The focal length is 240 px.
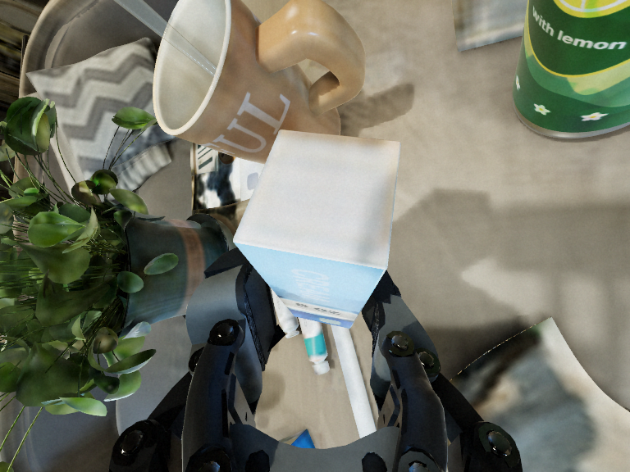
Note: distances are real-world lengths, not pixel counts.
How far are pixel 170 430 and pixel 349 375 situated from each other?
16.9 centimetres

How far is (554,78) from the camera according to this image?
97mm

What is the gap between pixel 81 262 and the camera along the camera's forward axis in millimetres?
198

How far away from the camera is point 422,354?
8.0 centimetres

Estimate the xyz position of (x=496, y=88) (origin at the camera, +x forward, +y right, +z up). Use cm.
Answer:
(15.9, 12.1, 9.9)

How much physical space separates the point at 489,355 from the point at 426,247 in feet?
0.25

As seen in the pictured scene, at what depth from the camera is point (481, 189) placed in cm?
16.1

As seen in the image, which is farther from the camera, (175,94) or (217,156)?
(217,156)

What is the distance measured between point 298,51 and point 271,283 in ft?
0.40

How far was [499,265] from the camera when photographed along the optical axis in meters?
0.15

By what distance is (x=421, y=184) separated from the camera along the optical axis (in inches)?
7.24

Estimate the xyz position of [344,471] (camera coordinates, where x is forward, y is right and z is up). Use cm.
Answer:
(5.2, 0.6, -5.2)

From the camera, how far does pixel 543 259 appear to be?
0.14m

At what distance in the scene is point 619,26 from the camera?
0.07 meters

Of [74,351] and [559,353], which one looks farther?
[74,351]

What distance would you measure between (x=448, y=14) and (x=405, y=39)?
0.102 feet

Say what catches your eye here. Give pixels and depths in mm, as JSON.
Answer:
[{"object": "green potted plant", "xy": [116, 242], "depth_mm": 243}, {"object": "white tube", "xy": [317, 357], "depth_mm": 212}, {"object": "clear plastic spoon", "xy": [170, 36], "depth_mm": 158}, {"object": "long white wrapped straw", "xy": [361, 402], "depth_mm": 199}]

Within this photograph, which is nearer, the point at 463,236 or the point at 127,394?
the point at 463,236
